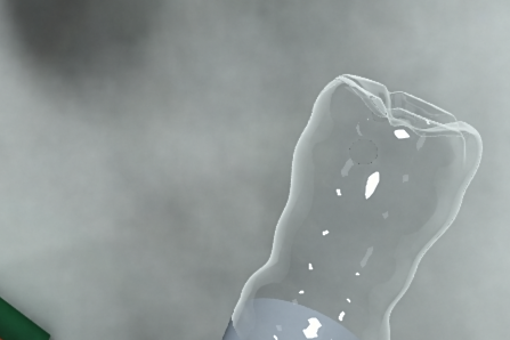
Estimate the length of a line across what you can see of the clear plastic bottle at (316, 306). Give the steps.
Actual size ≈ 6.8 cm
Opposite edges: (251, 276), (389, 339)
Size in the image = √((389 - 251)² + (339 - 276)²) = 152 px
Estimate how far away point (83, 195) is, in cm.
36.2
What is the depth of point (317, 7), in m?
0.346
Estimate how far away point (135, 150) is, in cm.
35.8
